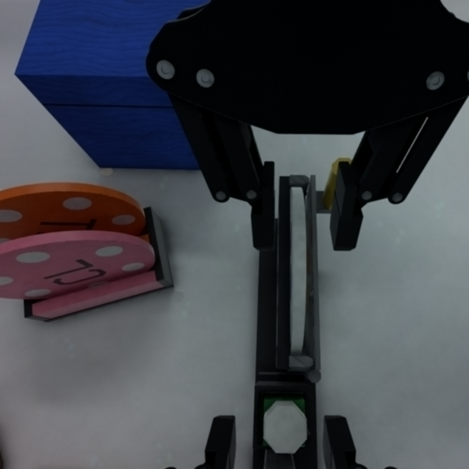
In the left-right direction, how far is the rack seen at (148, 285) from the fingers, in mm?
My estimate is 96 mm left.
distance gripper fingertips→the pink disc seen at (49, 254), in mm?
roughly 153 mm
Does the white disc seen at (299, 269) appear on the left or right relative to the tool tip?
The white disc seen at (299, 269)? right.
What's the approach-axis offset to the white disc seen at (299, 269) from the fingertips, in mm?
Approx. 43 mm.
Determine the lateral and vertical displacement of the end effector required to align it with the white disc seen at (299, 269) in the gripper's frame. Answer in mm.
The gripper should go 10 mm right and 53 mm up.
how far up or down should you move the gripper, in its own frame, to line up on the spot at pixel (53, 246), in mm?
The up/down move of the end effector in its own frame that lines it up with the spot at pixel (53, 246) is 60 mm up.
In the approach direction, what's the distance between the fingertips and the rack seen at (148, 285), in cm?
About 12.8 cm along the axis.
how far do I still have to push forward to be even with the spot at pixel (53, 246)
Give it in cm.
Approximately 6.2 cm.
